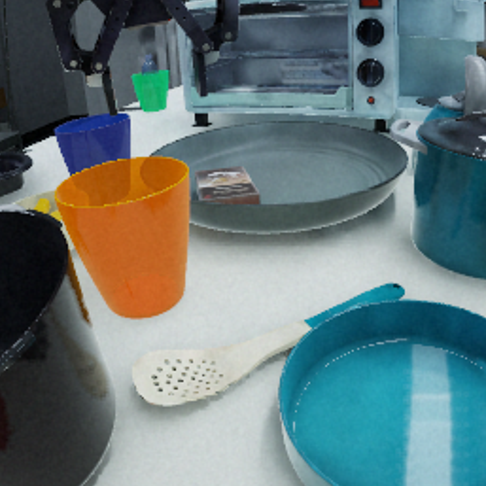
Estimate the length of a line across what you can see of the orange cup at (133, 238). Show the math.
Real size ≈ 6.5 cm
Opposite edges: (69, 238), (188, 238)
Size in pixels = 188 − 69 = 119 px
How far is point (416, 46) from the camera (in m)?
0.574
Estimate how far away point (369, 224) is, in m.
0.334
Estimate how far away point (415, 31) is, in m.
0.485
